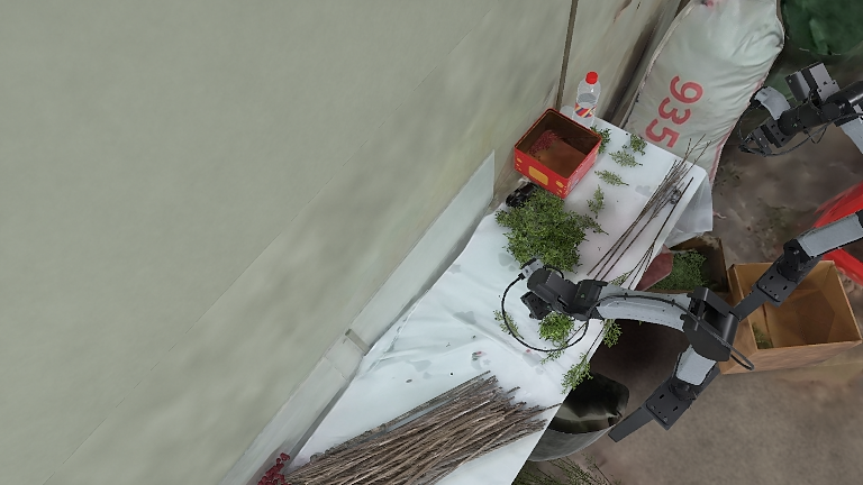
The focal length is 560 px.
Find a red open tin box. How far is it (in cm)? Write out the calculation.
Location: (557, 158)
Opposite edges: (526, 132), (587, 171)
Size in pixels = √((587 - 526)² + (171 - 132)²) = 72 px
Real size ≈ 22.2 cm
Distance = focal length × real size / size in pixels = 560 × 22.2 / 72 = 172.7 cm
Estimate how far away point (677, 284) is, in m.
2.12
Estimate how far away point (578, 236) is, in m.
1.57
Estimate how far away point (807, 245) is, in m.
1.37
